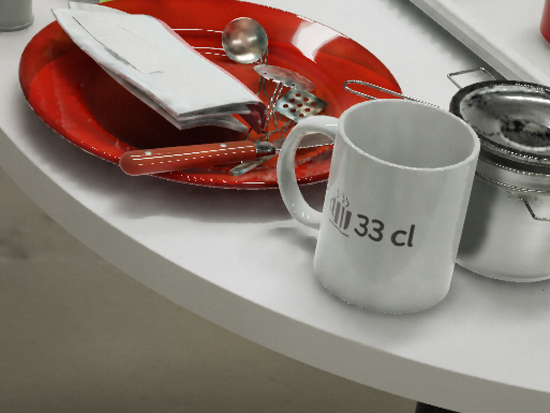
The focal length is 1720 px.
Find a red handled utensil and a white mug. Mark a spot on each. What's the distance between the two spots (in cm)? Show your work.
Red handled utensil: pixel (236, 153), depth: about 105.4 cm
White mug: pixel (378, 249), depth: about 96.3 cm
Gap in the image plane: about 10.0 cm
Depth gap = 105.4 - 96.3 = 9.1 cm
Distance = sqrt(gap in the image plane^2 + depth gap^2) = sqrt(10.0^2 + 9.1^2) = 13.5 cm
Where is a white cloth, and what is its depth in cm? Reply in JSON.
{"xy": [176, 78], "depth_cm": 110.0}
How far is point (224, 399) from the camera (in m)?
2.062
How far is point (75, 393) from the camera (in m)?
2.032
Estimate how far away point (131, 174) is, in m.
1.023
